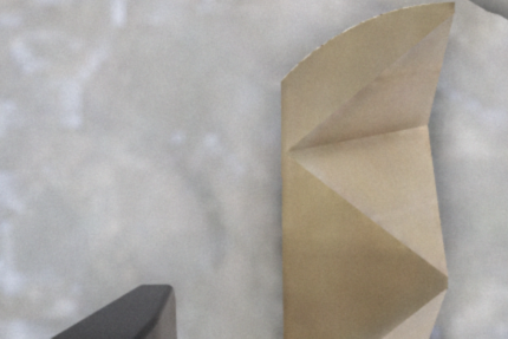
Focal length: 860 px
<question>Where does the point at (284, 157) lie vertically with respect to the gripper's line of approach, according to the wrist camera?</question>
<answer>up 1.8 cm</answer>
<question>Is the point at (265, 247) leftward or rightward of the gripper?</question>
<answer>left</answer>
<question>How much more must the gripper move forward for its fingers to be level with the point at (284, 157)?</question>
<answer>roughly 1.0 cm</answer>
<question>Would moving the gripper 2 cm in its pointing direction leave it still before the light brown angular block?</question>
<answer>no</answer>
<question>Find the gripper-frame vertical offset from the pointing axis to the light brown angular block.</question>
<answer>up 0.7 cm</answer>
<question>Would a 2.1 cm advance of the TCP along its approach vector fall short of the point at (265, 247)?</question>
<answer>yes</answer>
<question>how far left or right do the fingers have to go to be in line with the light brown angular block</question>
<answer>right 0.3 cm</answer>
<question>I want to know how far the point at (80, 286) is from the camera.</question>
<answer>roughly 13.3 cm</answer>
